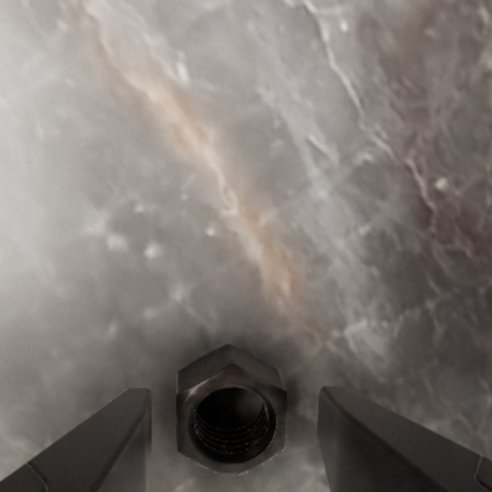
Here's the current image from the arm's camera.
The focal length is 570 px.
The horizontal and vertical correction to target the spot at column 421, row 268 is 3.8 cm to the right and 2.4 cm up.
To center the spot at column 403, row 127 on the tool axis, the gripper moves 3.3 cm to the right and 5.2 cm up.
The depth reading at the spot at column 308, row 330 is 11.6 cm.
